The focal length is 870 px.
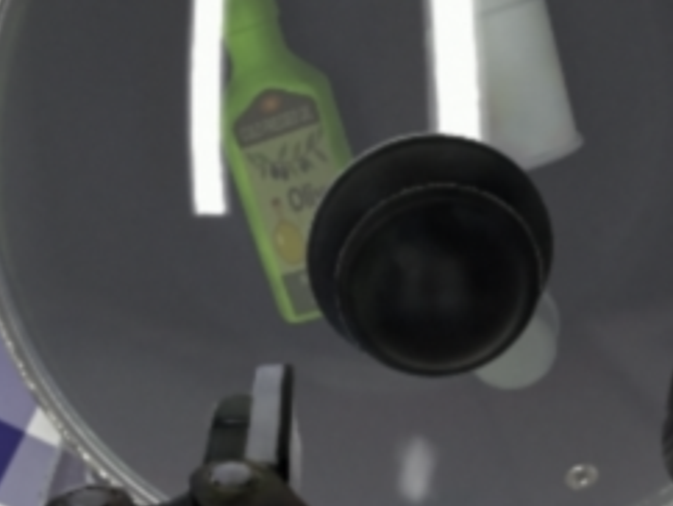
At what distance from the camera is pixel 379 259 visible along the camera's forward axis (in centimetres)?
18.7

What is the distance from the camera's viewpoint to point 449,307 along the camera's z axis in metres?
0.18

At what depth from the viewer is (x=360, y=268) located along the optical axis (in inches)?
7.52

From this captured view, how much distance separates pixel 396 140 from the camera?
207 mm

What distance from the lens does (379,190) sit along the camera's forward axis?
0.21 m

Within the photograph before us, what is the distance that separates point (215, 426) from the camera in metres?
0.14

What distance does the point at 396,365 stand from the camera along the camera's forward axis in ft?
0.66

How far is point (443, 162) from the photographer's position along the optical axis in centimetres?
20.5
